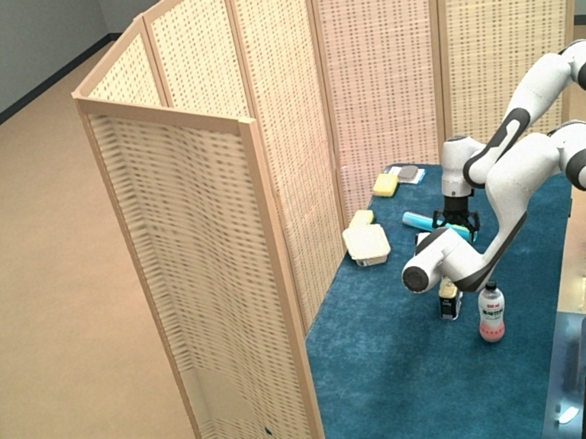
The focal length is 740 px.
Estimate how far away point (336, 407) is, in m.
2.039
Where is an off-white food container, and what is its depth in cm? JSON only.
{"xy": [360, 247], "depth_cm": 254.2}
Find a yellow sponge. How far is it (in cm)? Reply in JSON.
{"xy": [387, 188], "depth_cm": 285.0}
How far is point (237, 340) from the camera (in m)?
1.865
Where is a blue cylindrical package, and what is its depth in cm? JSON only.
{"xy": [423, 220], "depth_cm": 262.2}
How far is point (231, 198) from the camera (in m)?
1.528
